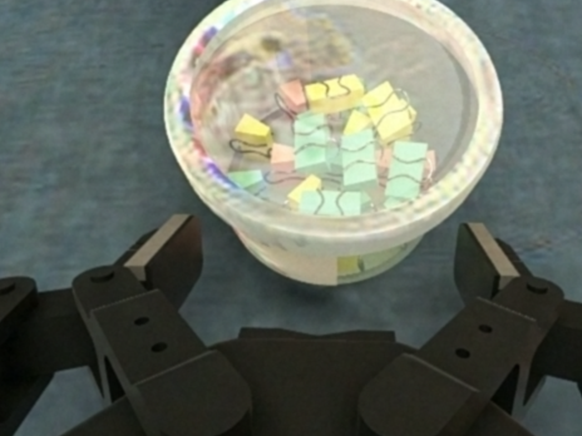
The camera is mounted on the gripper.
Range to the surface at 264,211? Answer in a sentence. Answer: From the lens, the surface at 264,211 is about 11.5 centimetres away.
depth from camera for the surface at 360,237
Answer in a sentence. Answer: As far as I can tell, the surface at 360,237 is 11.1 centimetres from the camera.
How do the surface at 506,269 and the surface at 523,332 compare, which is closer to the camera? Answer in a sentence. Answer: Between the surface at 506,269 and the surface at 523,332, the one that comes first in depth is the surface at 523,332.
dist the surface at 567,353 to the surface at 360,237? Answer in a sentence. Answer: The Euclidean distance from the surface at 567,353 to the surface at 360,237 measures 5.4 centimetres.
Give the depth of the surface at 366,399 relative to the camera. Answer in a sentence. Answer: In camera coordinates, the surface at 366,399 has a depth of 6.2 centimetres.
How far does the surface at 506,269 sit from the surface at 384,387? Answer in a sentence. Answer: The vector from the surface at 384,387 to the surface at 506,269 has a length of 6.3 centimetres.
Which is the closer of the two, the surface at 567,353 or the surface at 384,387? Answer in a sentence. Answer: Of the surface at 567,353 and the surface at 384,387, the camera is closer to the surface at 384,387.
